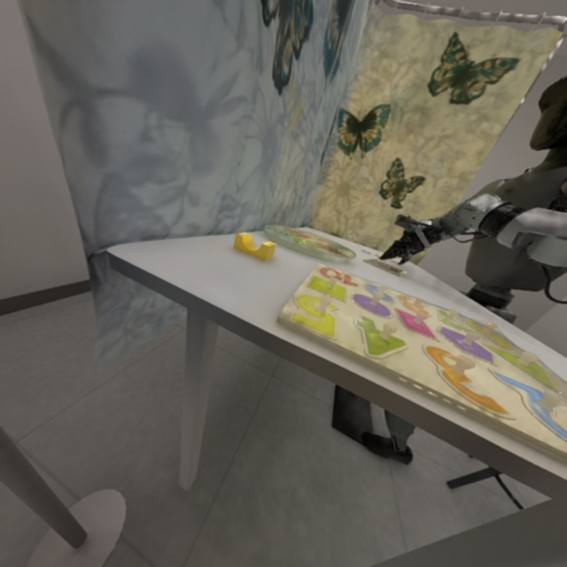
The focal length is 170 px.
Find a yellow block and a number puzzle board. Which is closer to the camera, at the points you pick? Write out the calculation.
Yellow block: at (244, 242), depth ~ 27.7 cm
Number puzzle board: at (519, 387), depth ~ 12.9 cm
Compare the depths: 12.9 < 27.7
Closer: number puzzle board
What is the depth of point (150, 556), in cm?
41.3
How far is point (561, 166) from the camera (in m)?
0.37
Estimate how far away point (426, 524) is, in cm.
59.0
